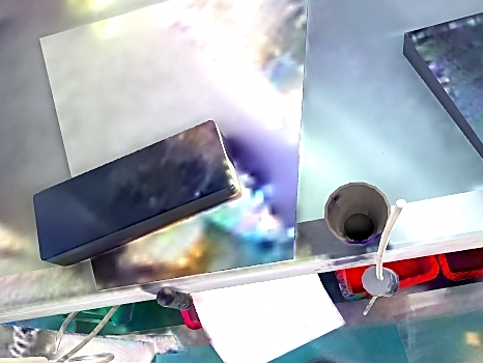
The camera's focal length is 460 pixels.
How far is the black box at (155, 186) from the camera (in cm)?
41.0
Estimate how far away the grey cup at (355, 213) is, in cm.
34.3
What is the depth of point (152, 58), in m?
0.482
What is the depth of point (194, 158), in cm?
39.1
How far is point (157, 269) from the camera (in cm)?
40.4
